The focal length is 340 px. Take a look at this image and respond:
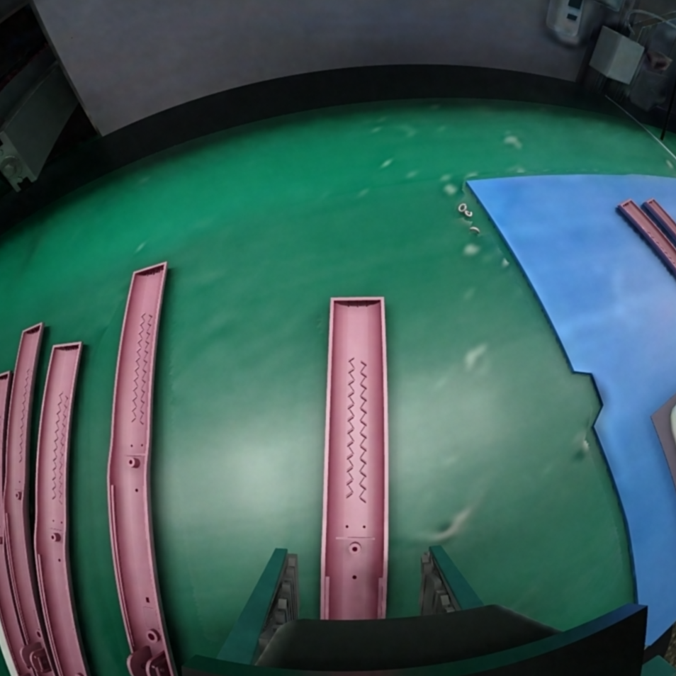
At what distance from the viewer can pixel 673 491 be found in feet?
0.408

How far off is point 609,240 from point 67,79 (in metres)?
0.684

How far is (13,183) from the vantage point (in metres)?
0.239

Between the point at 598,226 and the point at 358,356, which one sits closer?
the point at 358,356

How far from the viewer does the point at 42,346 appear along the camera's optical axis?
0.193 meters

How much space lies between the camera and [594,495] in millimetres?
137

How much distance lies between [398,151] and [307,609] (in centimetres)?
32.5

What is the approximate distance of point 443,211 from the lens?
226 millimetres

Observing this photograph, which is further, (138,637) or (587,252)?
(587,252)

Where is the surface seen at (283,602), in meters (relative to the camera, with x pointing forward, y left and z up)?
(0.066, 0.014, -0.066)

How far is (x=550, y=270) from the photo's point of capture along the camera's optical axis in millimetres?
197

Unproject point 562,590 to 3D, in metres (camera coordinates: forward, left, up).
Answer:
(0.116, -0.118, -0.132)

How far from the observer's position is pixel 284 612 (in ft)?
0.205

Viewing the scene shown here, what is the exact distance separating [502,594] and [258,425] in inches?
6.03

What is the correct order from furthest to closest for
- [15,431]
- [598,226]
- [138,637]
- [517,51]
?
[517,51] > [598,226] > [15,431] > [138,637]

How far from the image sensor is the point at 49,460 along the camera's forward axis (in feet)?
0.497

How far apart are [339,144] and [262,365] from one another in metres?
0.211
